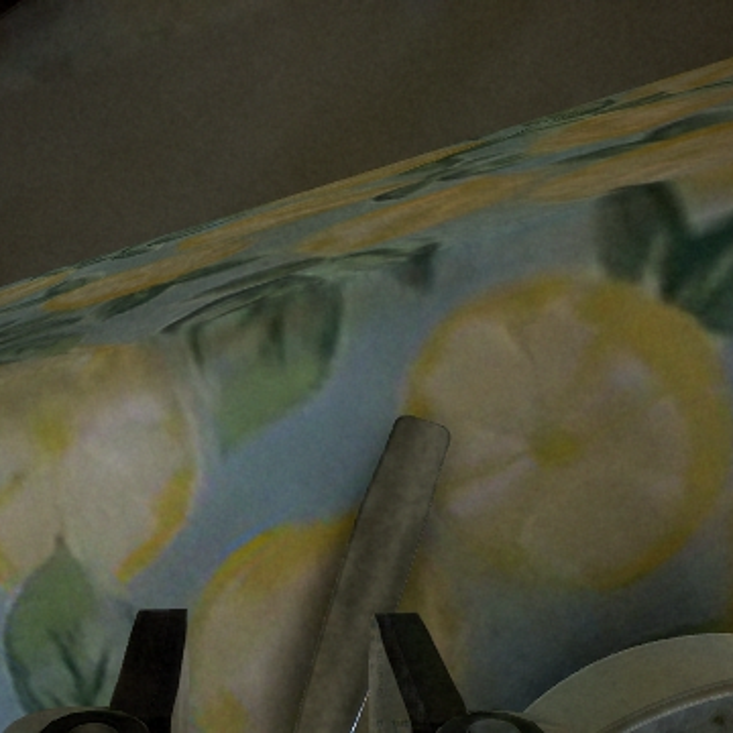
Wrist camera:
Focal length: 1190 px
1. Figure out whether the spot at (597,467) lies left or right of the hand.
Right.
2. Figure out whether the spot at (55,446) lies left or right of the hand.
Left.
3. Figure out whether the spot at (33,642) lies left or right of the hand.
Left.
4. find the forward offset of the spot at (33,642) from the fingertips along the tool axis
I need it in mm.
Approx. 121 millimetres.
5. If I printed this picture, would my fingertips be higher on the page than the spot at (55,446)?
No.
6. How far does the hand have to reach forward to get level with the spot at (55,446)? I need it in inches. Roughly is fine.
Approx. 5 inches.
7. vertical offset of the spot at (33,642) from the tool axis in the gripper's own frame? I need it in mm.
41 millimetres down.
